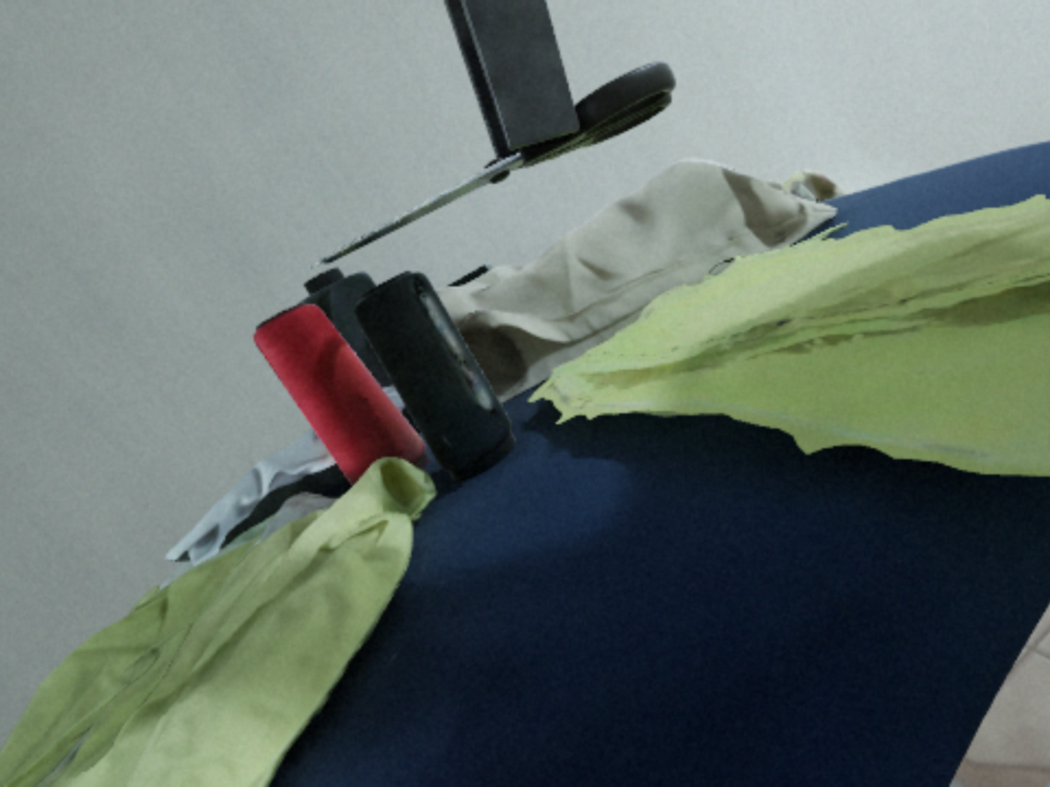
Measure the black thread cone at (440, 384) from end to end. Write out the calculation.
Physical size: about 12.2 cm
Endpoints: (382, 282), (489, 469)
Apparent size = sqrt((489 - 382)^2 + (469 - 282)^2) = 215 px
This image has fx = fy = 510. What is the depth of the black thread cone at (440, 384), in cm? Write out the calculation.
Distance = focal length * physical size / apparent size = 510 * 12.2 / 215 = 28.9 cm
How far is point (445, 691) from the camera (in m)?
0.154
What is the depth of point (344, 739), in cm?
15.8
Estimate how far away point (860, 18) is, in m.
1.050
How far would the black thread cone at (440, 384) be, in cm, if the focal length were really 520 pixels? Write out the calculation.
Distance = focal length * physical size / apparent size = 520 * 12.2 / 215 = 29.5 cm
